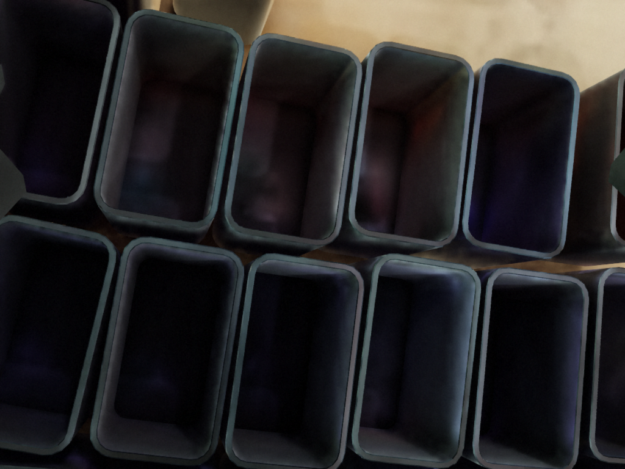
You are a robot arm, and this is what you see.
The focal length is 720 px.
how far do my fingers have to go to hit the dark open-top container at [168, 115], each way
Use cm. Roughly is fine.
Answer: 5 cm left, 3 cm down and 10 cm forward
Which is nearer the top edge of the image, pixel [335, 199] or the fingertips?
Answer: the fingertips
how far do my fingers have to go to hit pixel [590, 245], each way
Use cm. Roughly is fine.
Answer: 8 cm right, 6 cm down and 7 cm forward
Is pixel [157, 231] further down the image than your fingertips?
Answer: yes
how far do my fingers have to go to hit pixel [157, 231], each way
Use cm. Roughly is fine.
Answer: 4 cm left, 5 cm down and 6 cm forward
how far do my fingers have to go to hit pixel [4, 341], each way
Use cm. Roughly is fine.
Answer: 9 cm left, 9 cm down and 5 cm forward
